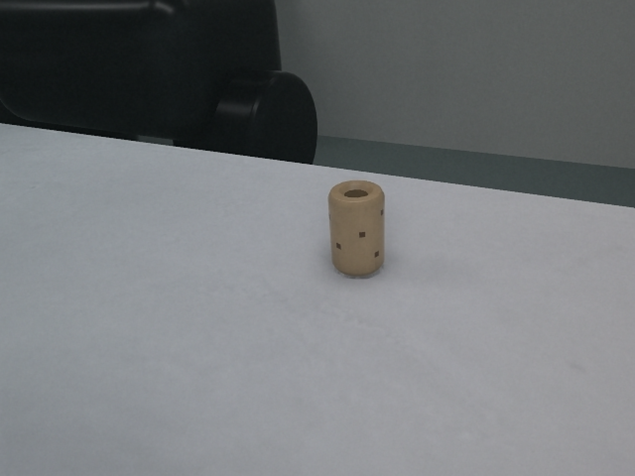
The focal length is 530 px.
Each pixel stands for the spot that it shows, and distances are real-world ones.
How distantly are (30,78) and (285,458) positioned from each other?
509mm

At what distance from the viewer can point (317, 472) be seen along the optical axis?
0.350 ft

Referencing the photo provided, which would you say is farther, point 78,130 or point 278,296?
point 78,130

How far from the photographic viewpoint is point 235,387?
128 millimetres

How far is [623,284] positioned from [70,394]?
0.153 m

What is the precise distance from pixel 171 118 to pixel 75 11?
0.385 feet

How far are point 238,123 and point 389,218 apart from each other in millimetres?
284

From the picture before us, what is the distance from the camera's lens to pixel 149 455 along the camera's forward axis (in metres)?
0.113

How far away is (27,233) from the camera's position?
205 millimetres

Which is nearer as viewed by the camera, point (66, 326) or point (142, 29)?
point (66, 326)

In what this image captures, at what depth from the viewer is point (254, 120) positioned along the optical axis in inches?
17.54

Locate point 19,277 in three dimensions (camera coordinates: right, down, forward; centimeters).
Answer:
(-10.0, 1.3, 17.8)

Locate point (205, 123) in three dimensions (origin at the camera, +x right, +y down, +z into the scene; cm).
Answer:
(-9.6, -9.9, 45.9)

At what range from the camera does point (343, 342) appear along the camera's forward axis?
0.140 m

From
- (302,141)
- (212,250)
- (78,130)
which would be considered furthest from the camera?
(78,130)

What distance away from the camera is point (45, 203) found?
0.746 ft

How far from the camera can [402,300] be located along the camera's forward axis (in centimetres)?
15.3

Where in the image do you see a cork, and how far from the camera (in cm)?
(361, 222), 15.4 cm
